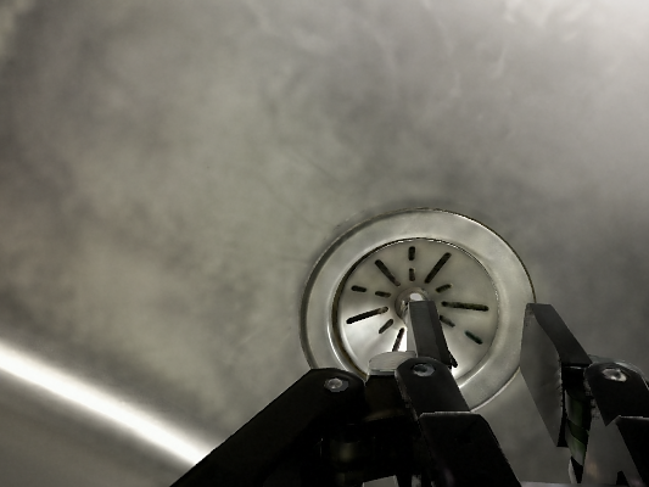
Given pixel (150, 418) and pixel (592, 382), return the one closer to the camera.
pixel (592, 382)
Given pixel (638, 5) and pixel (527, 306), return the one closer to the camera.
pixel (527, 306)
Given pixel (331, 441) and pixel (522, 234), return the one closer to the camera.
pixel (331, 441)
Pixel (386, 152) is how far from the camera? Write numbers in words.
two hundred sixty-four millimetres
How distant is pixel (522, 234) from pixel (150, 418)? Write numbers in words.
two hundred six millimetres
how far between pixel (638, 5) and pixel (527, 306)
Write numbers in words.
one hundred fifty-eight millimetres
